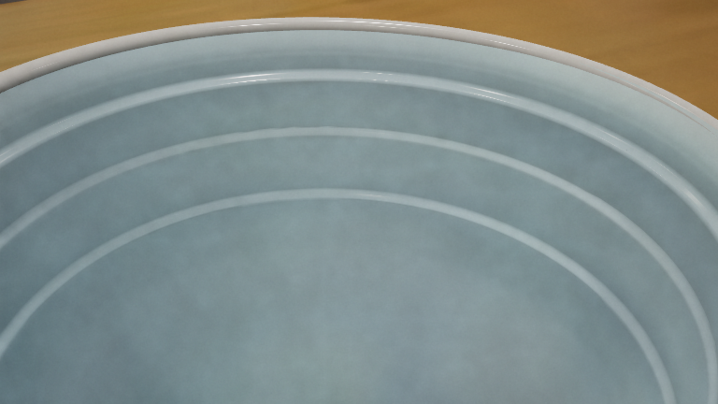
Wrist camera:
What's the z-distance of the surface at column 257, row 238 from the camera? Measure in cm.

13.1 cm

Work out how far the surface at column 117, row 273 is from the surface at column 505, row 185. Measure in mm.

61 mm

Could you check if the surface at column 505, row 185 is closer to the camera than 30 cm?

yes

